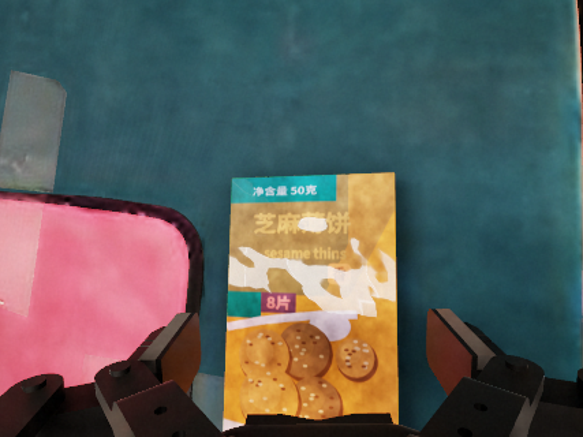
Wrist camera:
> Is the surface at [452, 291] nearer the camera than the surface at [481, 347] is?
no
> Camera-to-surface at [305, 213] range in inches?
The image puts the surface at [305, 213] at a depth of 7.5 in.
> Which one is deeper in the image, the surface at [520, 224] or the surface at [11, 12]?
Seen from the camera, of the surface at [11, 12] and the surface at [520, 224] the further one is the surface at [11, 12].
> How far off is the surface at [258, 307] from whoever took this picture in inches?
The range from the camera to the surface at [258, 307] is 7.5 in.
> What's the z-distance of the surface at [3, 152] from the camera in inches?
The surface at [3, 152] sits 10.7 in from the camera.
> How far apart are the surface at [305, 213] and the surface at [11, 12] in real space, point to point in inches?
Going straight from the surface at [305, 213] to the surface at [11, 12] covers 11.1 in.
